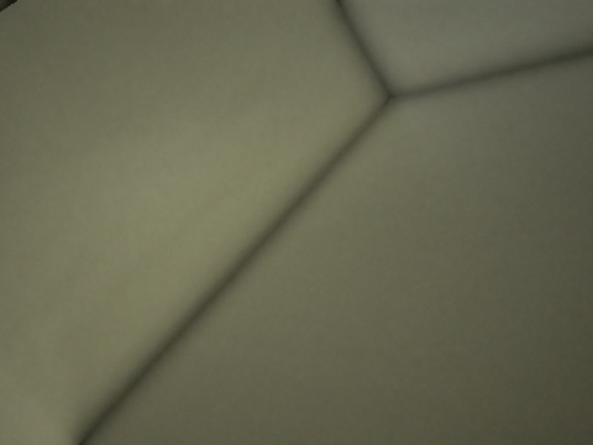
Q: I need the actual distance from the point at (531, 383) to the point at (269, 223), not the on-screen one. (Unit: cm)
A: 23.1 centimeters
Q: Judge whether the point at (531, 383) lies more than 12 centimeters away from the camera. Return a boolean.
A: true
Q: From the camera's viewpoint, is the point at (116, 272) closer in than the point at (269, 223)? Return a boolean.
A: true
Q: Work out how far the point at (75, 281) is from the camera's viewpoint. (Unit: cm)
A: 35.7 centimeters
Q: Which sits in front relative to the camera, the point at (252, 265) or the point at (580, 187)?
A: the point at (580, 187)
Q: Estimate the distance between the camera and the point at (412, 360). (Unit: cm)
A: 27.0 centimeters
